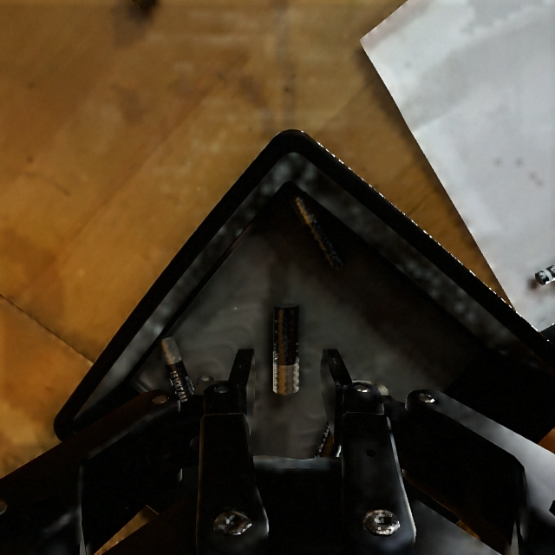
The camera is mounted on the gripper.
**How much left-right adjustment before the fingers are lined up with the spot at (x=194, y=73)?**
4.4 cm left.

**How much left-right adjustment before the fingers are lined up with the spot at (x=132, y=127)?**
7.6 cm left.

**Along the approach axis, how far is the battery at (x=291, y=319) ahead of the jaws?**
3.2 cm.

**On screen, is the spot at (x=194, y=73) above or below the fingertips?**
Above.

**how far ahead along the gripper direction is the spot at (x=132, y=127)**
4.1 cm.

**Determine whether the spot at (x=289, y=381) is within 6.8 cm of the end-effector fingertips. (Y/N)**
Y.

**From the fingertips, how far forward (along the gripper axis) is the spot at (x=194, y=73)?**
4.0 cm.

